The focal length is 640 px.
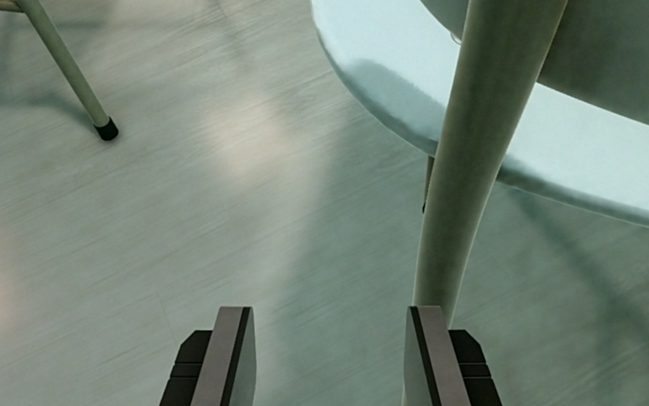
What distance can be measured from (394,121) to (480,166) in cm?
5.0

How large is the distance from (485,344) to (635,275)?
0.173 meters

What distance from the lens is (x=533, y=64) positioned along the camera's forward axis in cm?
15.1

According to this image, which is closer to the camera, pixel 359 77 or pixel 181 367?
pixel 181 367

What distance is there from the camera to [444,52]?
26.3 cm

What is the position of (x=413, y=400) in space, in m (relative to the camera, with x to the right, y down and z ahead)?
(0.018, 0.041, 0.134)

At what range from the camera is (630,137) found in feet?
0.846

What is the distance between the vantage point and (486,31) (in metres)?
0.143

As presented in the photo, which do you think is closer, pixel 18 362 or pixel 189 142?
pixel 18 362

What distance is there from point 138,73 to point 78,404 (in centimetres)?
47.9

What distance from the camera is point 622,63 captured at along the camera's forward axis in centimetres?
16.1

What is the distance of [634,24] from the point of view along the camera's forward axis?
14.7 cm

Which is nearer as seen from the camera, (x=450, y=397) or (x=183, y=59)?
(x=450, y=397)

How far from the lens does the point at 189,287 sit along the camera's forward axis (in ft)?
2.425

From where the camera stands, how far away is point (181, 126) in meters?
0.874

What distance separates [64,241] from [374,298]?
1.299ft

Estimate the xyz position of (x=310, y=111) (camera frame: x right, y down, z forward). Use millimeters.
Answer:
(-19, -121, 852)

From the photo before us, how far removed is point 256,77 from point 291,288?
33.2cm

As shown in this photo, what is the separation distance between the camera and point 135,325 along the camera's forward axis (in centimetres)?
72.4

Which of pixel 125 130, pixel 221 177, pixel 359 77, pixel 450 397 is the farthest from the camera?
pixel 125 130

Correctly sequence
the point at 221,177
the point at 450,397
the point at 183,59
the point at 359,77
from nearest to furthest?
the point at 450,397, the point at 359,77, the point at 221,177, the point at 183,59

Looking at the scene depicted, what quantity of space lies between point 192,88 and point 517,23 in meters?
0.816

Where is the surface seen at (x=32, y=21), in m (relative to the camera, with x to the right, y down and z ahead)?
(-0.329, -0.203, 0.721)
